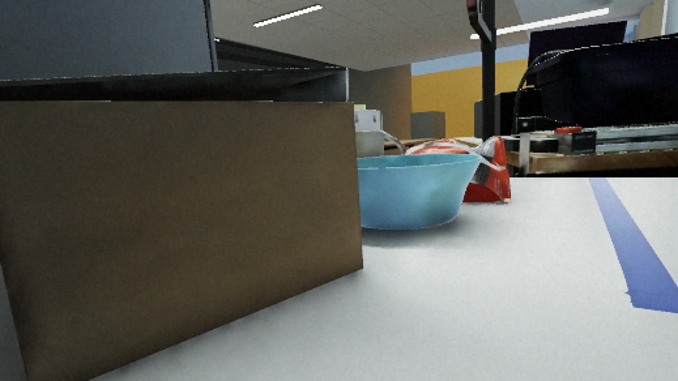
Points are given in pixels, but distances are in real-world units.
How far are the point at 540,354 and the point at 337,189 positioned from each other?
14.6 centimetres

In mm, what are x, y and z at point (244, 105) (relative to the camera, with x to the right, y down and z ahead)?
(-52, -47, 201)

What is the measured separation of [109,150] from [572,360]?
218 mm

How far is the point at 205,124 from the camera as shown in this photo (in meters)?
0.19

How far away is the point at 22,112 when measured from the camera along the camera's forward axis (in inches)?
5.48

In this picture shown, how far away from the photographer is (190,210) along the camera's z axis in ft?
0.60

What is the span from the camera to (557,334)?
0.17 m

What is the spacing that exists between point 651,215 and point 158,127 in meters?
0.44

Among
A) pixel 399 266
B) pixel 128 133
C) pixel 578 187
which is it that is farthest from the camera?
pixel 578 187

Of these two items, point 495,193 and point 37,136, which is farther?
point 495,193

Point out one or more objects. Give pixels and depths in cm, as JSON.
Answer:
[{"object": "cardboard box", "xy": [73, 172], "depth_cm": 15.1}, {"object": "blue bowl", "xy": [436, 180], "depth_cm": 34.6}]

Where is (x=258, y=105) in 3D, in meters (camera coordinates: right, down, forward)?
(-0.046, -0.048, 0.206)

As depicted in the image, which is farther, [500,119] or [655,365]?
[500,119]

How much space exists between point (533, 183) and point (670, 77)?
0.51 metres

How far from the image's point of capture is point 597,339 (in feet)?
0.55

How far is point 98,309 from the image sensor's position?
6.25 inches

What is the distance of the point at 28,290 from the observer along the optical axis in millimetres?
142

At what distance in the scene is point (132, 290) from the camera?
0.17m
